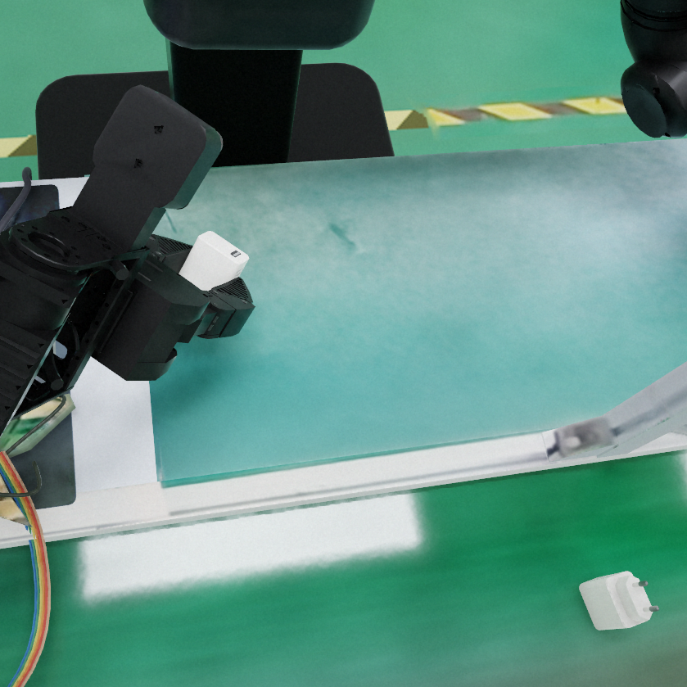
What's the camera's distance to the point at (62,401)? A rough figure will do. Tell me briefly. The depth of the point at (62,401) is 0.62 meters.
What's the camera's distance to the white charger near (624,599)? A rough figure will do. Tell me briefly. The depth of the white charger near (624,599) is 0.61 meters.
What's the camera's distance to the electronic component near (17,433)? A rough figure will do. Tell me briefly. The depth of the electronic component near (17,433) is 0.61 meters.
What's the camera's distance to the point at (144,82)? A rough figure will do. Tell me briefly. The depth of the point at (144,82) is 1.29 meters.
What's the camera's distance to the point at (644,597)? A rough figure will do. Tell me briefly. The depth of the point at (644,597) is 0.60 meters.
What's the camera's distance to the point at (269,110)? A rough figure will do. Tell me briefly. The depth of the point at (269,110) is 0.97 meters.
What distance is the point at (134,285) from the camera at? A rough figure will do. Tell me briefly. The depth at the point at (134,285) is 0.43 meters.
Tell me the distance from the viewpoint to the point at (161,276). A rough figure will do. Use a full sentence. From where the picture was taken, the point at (161,276) is about 0.46 meters away.
